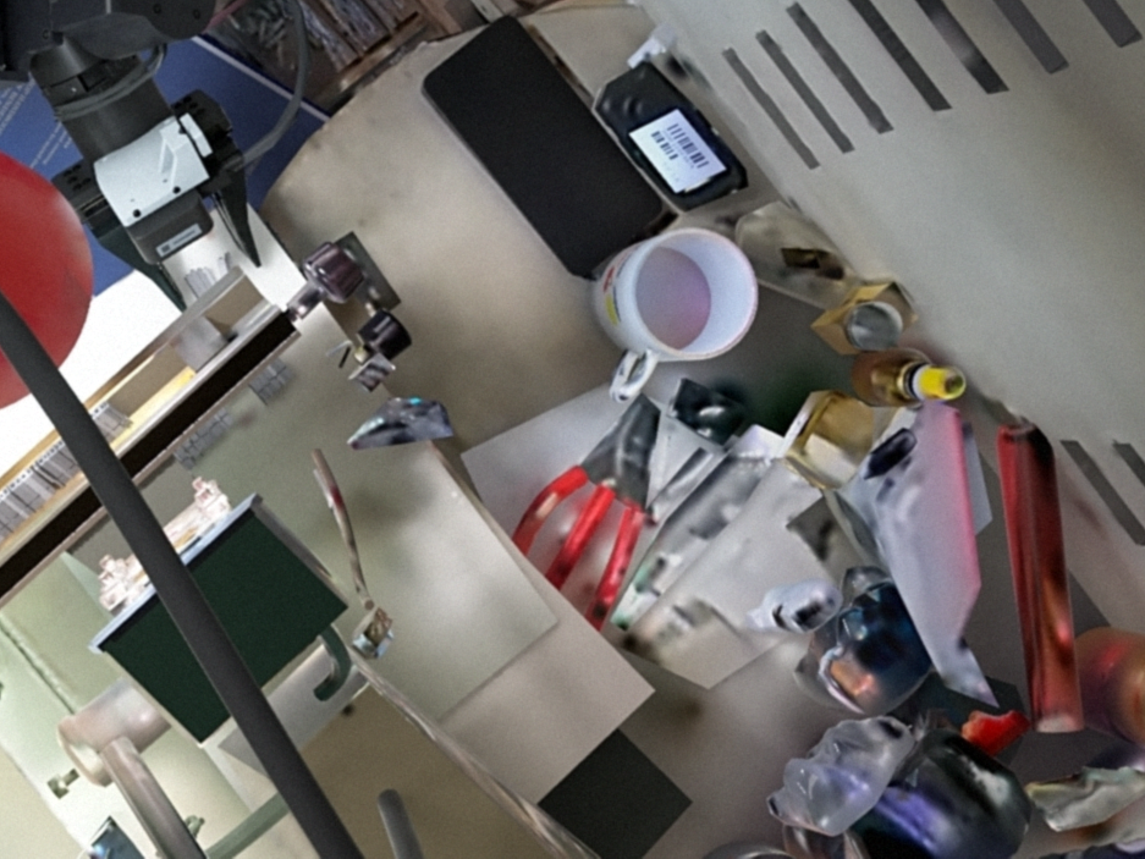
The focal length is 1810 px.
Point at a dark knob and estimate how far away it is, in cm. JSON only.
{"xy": [341, 270], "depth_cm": 92.9}
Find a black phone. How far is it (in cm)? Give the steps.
Pixel: (479, 88)
Edges: (463, 46), (622, 245)
Size in pixels = √((622 - 463)² + (245 - 46)²) = 255 px
Actual size ≈ 16.9 cm
Depth = focal length × actual size / size in pixels = 1810 × 16.9 / 255 = 120.0 cm
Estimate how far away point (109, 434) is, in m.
0.941
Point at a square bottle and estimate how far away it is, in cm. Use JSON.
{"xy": [869, 325], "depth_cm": 111.9}
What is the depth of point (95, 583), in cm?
105.7
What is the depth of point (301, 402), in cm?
107.8
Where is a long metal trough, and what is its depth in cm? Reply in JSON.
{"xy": [166, 409], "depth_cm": 91.5}
